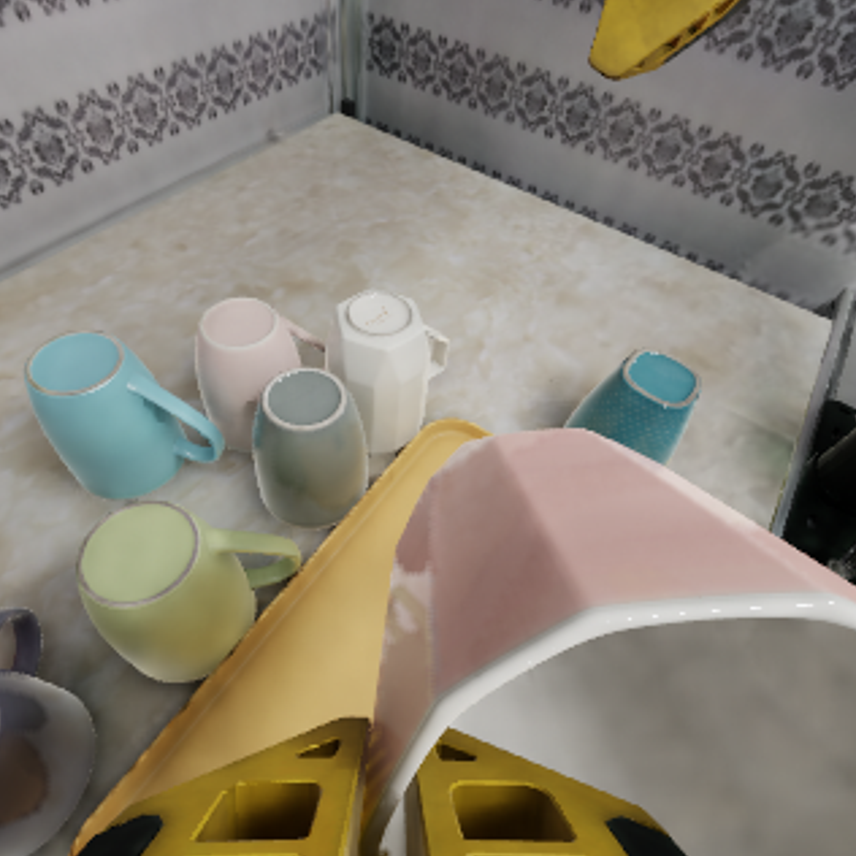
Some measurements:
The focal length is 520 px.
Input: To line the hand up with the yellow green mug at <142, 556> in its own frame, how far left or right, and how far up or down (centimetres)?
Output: Left by 12.5 centimetres / down by 5.4 centimetres
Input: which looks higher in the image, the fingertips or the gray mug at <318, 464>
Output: The gray mug at <318, 464>
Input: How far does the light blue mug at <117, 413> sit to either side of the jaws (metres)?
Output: Left by 0.174 metres
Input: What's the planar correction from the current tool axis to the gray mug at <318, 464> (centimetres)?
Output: Left by 4.7 centimetres / down by 3.0 centimetres
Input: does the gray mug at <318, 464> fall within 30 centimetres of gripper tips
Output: Yes
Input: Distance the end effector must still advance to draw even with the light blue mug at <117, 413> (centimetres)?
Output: Around 25.5 centimetres
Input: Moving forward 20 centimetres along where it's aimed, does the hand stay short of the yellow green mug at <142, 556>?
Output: No
